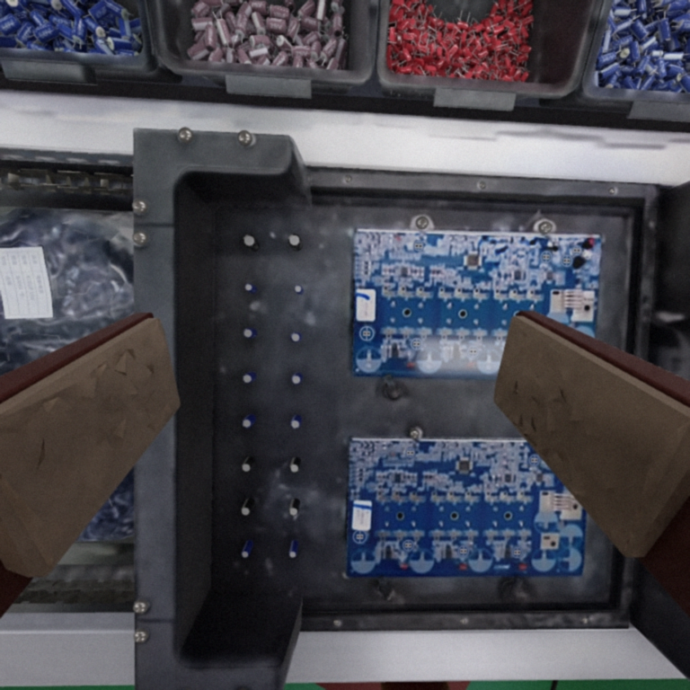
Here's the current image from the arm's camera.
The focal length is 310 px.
Say whether I should move up or down, in my camera's view, to point at point <480, 211>.
[A] down
[B] up
Answer:
B
Work out how much the end effector should move sideways and vertically to point at point <302, 512>.
[A] left: 1.0 inches / up: 6.0 inches
[B] right: 1.0 inches / down: 6.0 inches
[C] right: 1.0 inches / up: 6.0 inches
[D] left: 1.0 inches / down: 6.0 inches
Answer:
D
How far should you strafe to line up with point <480, 211>?
[A] right: 3.8 inches
[B] left: 3.8 inches
Answer:
A
if the hand moves 4.7 inches straight ahead, does it still fall short of point <630, 42>
[A] No
[B] Yes
Answer:
B
Need to align with point <630, 42>: what's my horizontal and vertical correction?
[A] right: 7.4 inches / up: 5.1 inches
[B] right: 7.4 inches / down: 5.1 inches
[C] left: 7.4 inches / up: 5.1 inches
[D] left: 7.4 inches / down: 5.1 inches
Answer:
A
how far ahead along the gripper direction is point <480, 211>
[A] 3.5 inches
[B] 18.2 inches
[C] 6.1 inches
[D] 10.5 inches
Answer:
C
